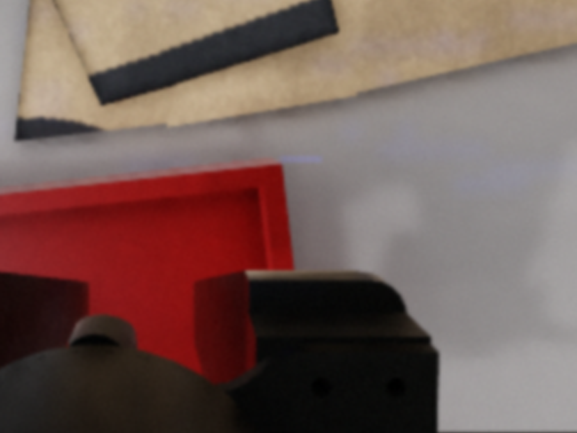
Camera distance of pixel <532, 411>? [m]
0.303 metres, roughly.
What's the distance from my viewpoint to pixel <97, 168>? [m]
Roughly 0.260 metres.
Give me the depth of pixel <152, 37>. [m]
0.240 metres, roughly.
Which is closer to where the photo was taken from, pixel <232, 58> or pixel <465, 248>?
Pixel <232, 58> is nearer.
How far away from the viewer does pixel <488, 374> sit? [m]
Its depth is about 0.298 metres.
